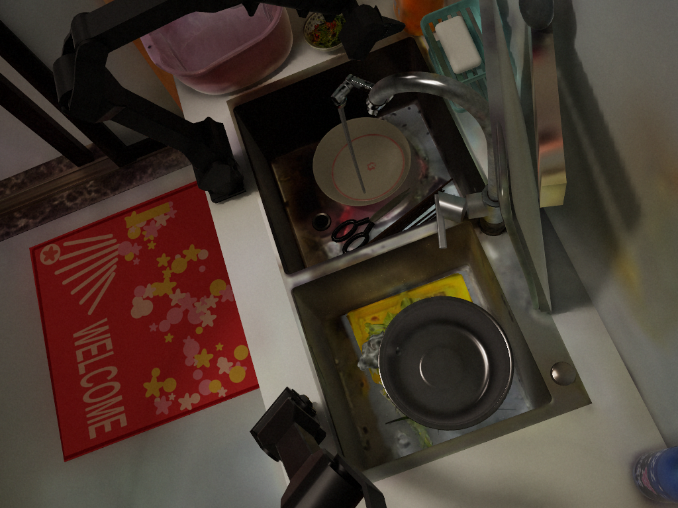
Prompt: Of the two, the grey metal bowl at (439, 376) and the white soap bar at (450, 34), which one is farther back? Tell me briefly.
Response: My answer is the grey metal bowl.

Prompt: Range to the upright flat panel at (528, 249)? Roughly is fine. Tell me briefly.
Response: That's 73cm.

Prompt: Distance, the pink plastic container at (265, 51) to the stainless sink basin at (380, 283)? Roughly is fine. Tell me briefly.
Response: Somewhere around 48cm.

